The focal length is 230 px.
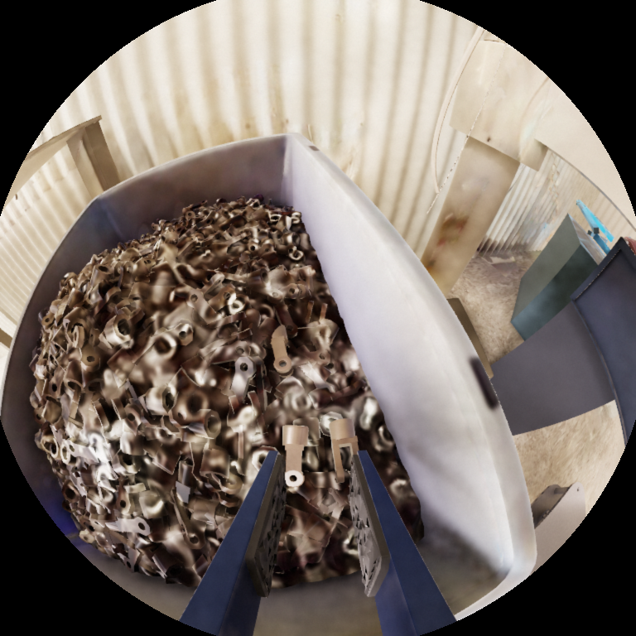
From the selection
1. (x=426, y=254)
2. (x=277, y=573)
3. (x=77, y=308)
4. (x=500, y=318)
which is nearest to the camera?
(x=277, y=573)

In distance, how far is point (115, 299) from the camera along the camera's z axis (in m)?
0.100

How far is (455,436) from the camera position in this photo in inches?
2.65

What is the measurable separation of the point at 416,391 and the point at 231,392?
3.71 inches

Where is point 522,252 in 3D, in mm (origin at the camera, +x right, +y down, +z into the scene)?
(1502, -476, 1164)

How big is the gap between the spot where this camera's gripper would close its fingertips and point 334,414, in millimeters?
49

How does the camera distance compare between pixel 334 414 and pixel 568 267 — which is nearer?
pixel 334 414

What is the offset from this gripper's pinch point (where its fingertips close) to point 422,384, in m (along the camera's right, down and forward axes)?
(0.044, -0.037, 0.009)

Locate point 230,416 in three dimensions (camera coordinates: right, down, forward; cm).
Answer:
(-4.6, 5.2, 10.7)

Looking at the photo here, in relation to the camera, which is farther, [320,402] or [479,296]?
[479,296]

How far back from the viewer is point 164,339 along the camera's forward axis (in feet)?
0.338

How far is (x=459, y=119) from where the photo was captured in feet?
0.571

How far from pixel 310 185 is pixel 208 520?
0.257m

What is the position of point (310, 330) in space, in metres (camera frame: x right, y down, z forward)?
(-0.005, 0.008, 0.161)

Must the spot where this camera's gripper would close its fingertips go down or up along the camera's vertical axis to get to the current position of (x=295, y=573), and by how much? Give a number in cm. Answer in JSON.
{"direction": "down", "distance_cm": 6.1}

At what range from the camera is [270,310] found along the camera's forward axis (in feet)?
0.531

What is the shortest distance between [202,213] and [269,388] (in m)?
0.209

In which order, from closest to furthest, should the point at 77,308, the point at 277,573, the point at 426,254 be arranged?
the point at 277,573
the point at 77,308
the point at 426,254

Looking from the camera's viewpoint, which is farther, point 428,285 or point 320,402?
point 320,402

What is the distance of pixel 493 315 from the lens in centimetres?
86.7

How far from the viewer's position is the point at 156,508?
0.226 feet

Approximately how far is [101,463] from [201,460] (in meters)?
0.066

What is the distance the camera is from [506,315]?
86.5 cm

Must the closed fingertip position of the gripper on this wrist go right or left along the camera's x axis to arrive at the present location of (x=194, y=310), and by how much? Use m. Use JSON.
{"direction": "left", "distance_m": 0.076}

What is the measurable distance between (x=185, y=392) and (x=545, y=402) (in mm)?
876

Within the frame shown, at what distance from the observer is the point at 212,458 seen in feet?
0.290

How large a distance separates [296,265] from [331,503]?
0.185m
